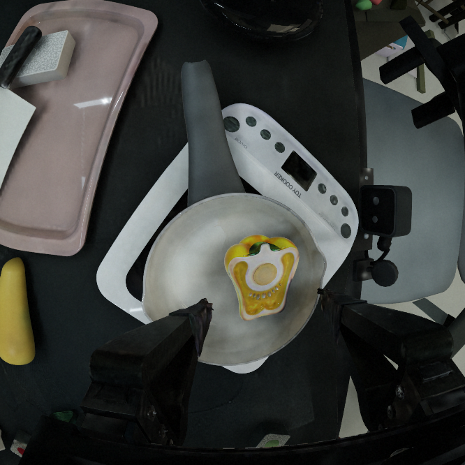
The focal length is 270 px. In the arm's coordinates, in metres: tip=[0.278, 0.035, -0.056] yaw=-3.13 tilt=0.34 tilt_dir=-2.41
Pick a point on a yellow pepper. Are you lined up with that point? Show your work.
Yellow pepper: pixel (255, 261)
Spot straight below the gripper: (252, 285)
Gap right in the image ≈ 0.001 m
Gap up in the image ≈ 0.017 m
Image right, in the arm's axes = (cos(yaw), sin(yaw)) = (cos(-3.13), sin(-3.13)) = (-1.000, -0.012)
Image up, in the arm's axes = (-sin(yaw), cos(yaw)) = (0.012, -1.000)
Move = gap right × image right + gap up × image up = 0.001 × (-1.000, -0.012) + 0.017 × (0.012, -1.000) = (-0.001, -0.017) m
Target = tip + move = (0.278, 0.035) + (-0.001, -0.017) = (0.277, 0.018) m
Distance to move = √((-0.001)² + (-0.017)²) = 0.017 m
Lined up (within 0.02 m)? 0.017 < 0.02, so yes
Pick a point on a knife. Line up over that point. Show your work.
Knife: pixel (12, 114)
Spot straight below the gripper: (252, 285)
Gap right in the image ≈ -0.179 m
Gap up in the image ≈ 0.144 m
Image right, in the arm's axes = (cos(yaw), sin(yaw)) = (cos(-3.13), sin(-3.13)) = (-1.000, -0.012)
Image up, in the arm's axes = (-sin(yaw), cos(yaw)) = (0.012, -1.000)
Move = gap right × image right + gap up × image up = -0.179 × (-1.000, -0.012) + 0.144 × (0.012, -1.000) = (0.181, -0.142) m
Target = tip + move = (0.278, 0.035) + (0.181, -0.142) = (0.459, -0.107) m
Distance to move = √(0.181² + (-0.142)²) = 0.230 m
Lined up already (within 0.02 m)? 0.230 ≥ 0.02, so no
